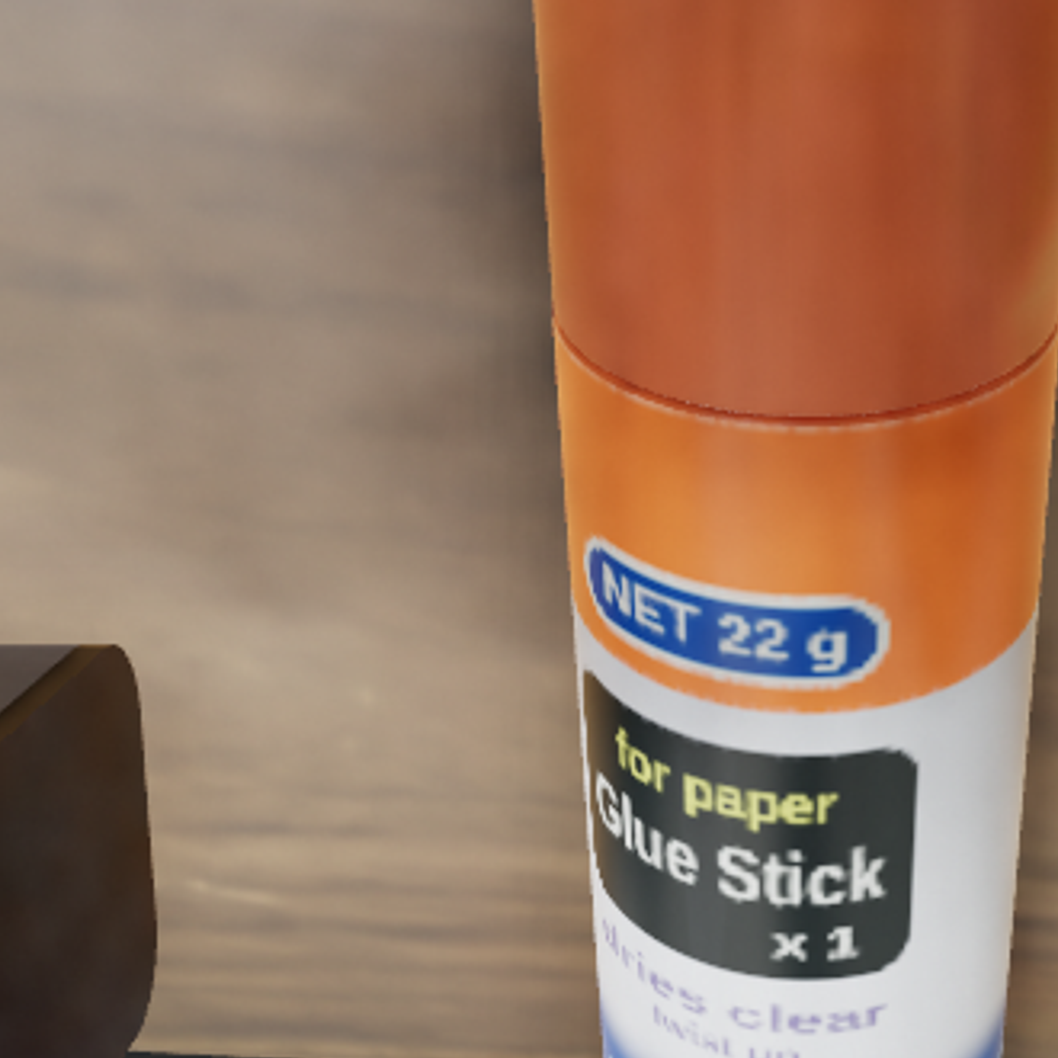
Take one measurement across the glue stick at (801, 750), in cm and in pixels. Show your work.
Actual size ≈ 2.6 cm
Opposite edges: (583, 745), (1025, 756)
Apparent size = √((1025 − 583)² + (756 − 745)²) = 442 px
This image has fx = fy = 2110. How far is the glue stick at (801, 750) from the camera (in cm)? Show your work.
Depth = focal length × actual size / apparent size = 2110 × 2.6 / 442 = 12.4 cm
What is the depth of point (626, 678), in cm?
11.7
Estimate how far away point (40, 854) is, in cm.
10.0
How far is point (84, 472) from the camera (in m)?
0.137
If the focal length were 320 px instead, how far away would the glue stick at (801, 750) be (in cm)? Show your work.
Depth = focal length × actual size / apparent size = 320 × 2.6 / 442 = 1.9 cm
